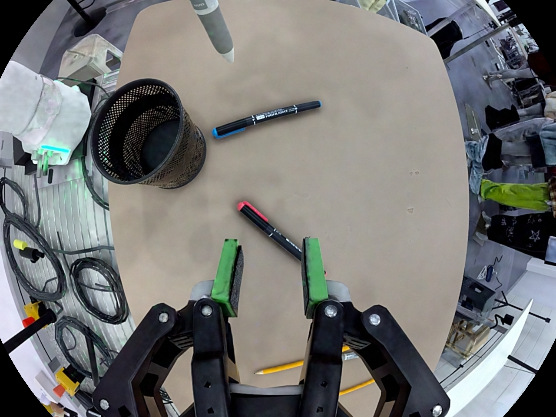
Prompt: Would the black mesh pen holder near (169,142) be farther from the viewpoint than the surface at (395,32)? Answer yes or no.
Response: No

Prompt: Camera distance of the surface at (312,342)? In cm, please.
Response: About 6.5 cm

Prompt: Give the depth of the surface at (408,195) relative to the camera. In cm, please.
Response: About 26.8 cm

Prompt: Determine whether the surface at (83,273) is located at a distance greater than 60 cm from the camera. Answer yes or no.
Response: No

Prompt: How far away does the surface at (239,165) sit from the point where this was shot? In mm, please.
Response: About 228 mm

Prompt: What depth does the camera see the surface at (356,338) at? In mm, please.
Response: About 69 mm

